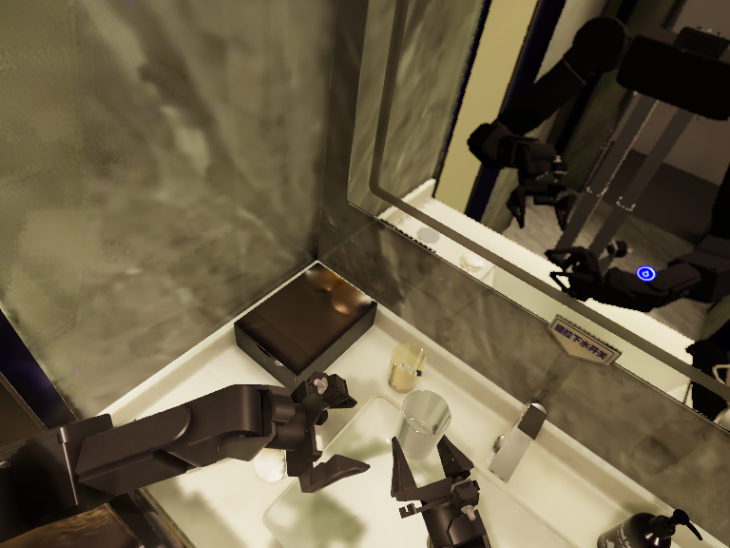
- line length the tap lever @ x=527, y=426 to the clear tumbler @ x=429, y=427: 0.179m
- camera depth of the tap lever @ x=527, y=426: 0.743m
- the dark brown box @ x=336, y=313 depth value: 0.977m
- the clear tumbler @ x=429, y=427 depth (from camera): 0.682m
